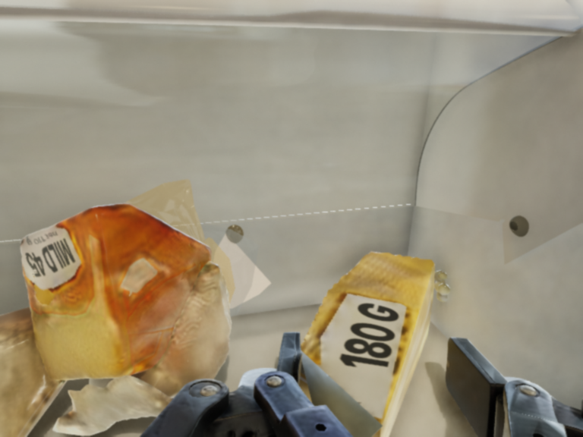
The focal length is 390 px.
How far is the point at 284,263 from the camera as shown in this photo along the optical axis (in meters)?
0.207

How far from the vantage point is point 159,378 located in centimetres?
12.7

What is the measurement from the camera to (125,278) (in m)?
0.125

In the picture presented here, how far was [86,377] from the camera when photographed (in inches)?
4.94

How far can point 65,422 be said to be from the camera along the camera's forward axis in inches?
5.36

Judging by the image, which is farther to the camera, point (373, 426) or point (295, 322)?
point (295, 322)

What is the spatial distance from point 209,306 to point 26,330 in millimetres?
65

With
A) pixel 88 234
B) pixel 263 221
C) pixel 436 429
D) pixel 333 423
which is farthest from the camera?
pixel 263 221

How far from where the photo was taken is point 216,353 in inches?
5.51

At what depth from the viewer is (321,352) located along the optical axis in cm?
14.9

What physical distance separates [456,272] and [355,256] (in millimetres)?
54

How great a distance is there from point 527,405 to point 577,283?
0.045 metres

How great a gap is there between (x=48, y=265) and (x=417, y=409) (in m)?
0.146

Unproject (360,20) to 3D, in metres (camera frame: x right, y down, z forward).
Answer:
(0.017, -0.049, 0.097)

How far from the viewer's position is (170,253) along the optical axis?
14.1 centimetres

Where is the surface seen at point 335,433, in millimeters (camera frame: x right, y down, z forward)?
(10, 48, 86)

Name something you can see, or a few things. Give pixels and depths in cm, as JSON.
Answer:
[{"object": "orange cheese wedge", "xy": [127, 302], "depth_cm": 12.4}]

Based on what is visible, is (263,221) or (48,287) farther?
(263,221)
